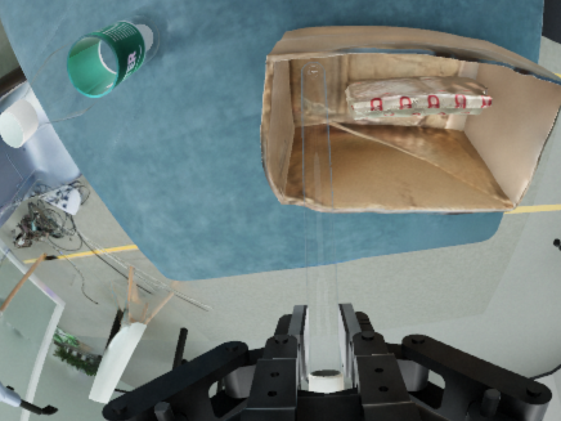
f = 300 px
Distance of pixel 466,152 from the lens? Approximately 0.304 meters
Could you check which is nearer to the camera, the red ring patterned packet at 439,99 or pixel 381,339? Pixel 381,339
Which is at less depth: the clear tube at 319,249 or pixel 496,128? The clear tube at 319,249
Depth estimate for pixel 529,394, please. Approximately 0.049 meters
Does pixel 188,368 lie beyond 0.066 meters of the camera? Yes
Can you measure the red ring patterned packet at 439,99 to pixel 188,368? Approximately 0.280 meters
